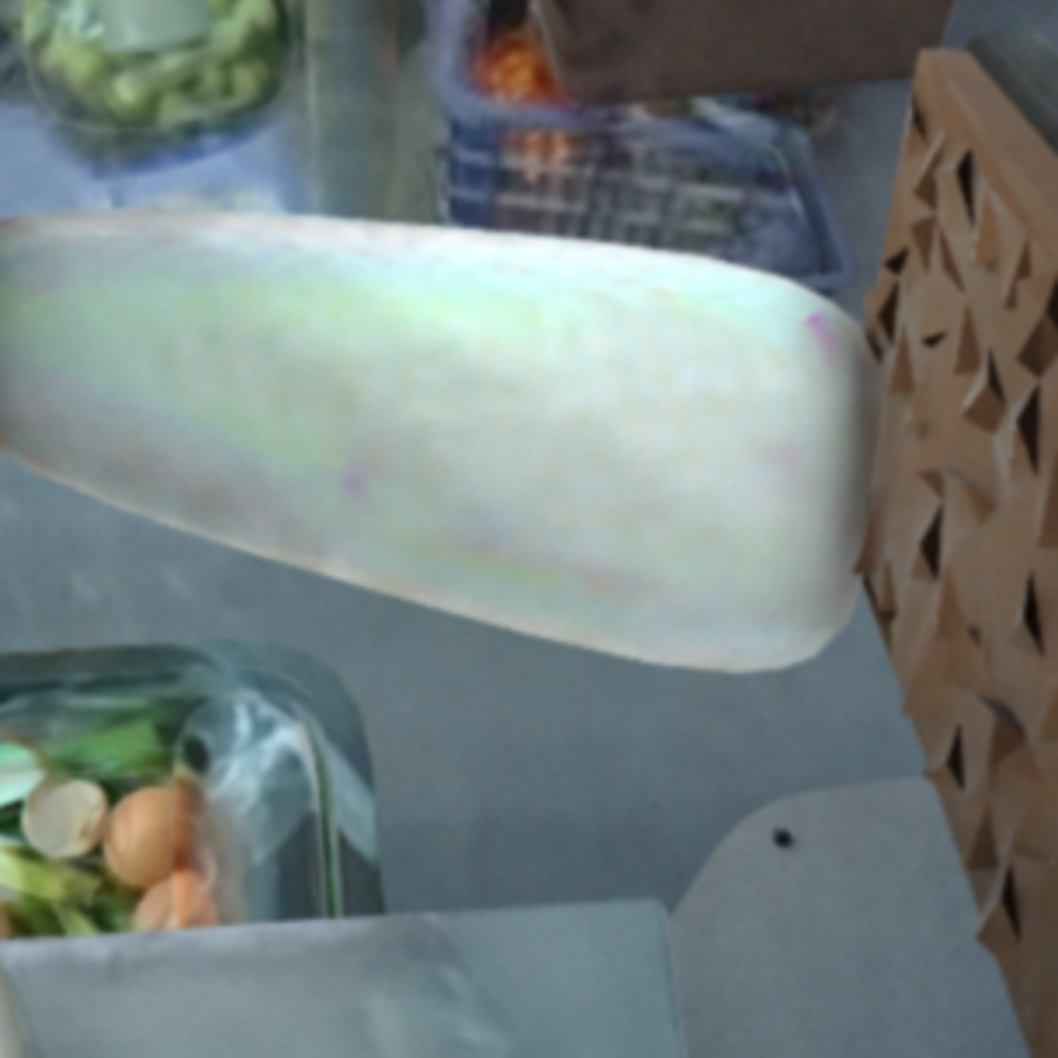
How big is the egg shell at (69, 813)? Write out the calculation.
Physical size ≈ 4.0 cm
Opposite edges: (20, 813), (107, 813)
Size in pixels = 107 - 20 = 87 px
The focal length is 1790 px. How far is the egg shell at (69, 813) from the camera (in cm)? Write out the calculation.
Distance = focal length * physical size / size in pixels = 1790 * 4.0 / 87 = 82.3 cm
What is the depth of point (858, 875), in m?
0.901
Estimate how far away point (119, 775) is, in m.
0.872
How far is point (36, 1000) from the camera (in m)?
0.426
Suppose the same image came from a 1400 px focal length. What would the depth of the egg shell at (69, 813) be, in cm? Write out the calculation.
Distance = focal length * physical size / size in pixels = 1400 * 4.0 / 87 = 64.4 cm
